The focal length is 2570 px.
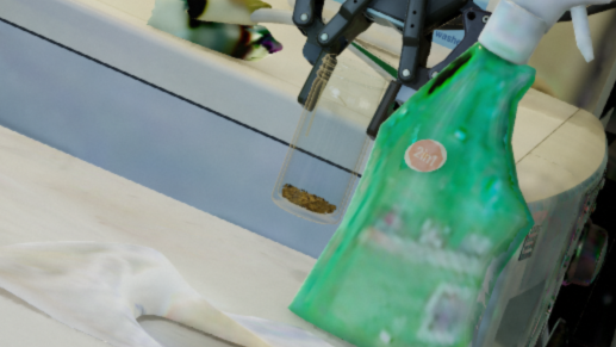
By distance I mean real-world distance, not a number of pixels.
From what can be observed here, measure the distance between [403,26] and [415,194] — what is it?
16.4 cm

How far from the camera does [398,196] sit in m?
1.51

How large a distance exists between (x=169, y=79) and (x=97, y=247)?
406 millimetres

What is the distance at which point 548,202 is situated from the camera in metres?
1.85

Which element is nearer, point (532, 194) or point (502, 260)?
point (502, 260)

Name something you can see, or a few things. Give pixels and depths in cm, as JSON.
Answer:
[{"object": "scrub brush", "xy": [223, 33], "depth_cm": 185.5}, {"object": "clear cylindrical container", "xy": [327, 180], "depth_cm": 162.3}, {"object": "white cloth", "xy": [75, 291], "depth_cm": 136.9}, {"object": "green spray bottle", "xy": [437, 191], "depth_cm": 150.6}]

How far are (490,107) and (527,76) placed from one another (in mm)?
30

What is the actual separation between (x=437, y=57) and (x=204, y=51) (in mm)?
468

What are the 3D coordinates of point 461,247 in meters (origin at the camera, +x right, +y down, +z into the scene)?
(0.090, 0.043, 1.504)

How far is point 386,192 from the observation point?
151.8 cm

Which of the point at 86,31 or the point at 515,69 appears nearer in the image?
the point at 515,69

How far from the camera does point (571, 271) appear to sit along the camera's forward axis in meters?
2.10

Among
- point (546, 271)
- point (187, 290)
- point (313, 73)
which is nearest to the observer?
point (187, 290)

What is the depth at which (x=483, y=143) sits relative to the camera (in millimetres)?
1509

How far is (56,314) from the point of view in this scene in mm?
1340

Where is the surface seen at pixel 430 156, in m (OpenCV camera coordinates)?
(0.072, -0.010, 1.509)

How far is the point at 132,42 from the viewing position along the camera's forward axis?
71.78 inches

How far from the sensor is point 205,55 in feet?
5.97
